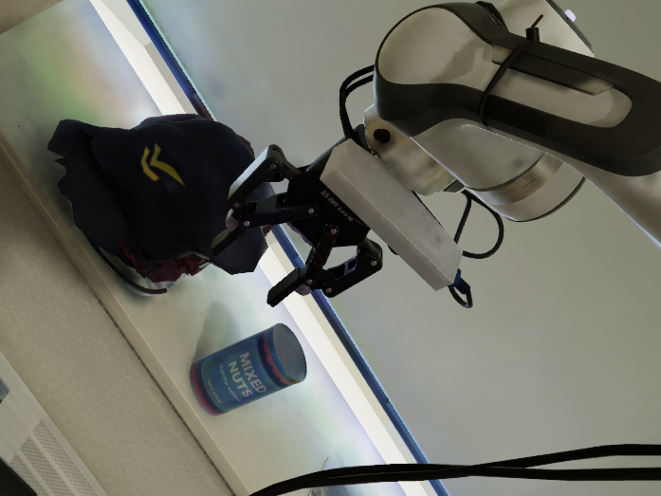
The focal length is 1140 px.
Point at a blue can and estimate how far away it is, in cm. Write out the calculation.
Pixel: (236, 380)
Edge pixels: (193, 392), (302, 347)
Apparent size = sqrt((302 - 193)^2 + (392 - 347)^2) = 118 px
Real size ≈ 13.6 cm
Depth = focal length * real size / apparent size = 1140 * 13.6 / 118 = 131.4 cm
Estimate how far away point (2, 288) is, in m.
1.273
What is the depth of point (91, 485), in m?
1.348
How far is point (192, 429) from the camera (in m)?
1.317
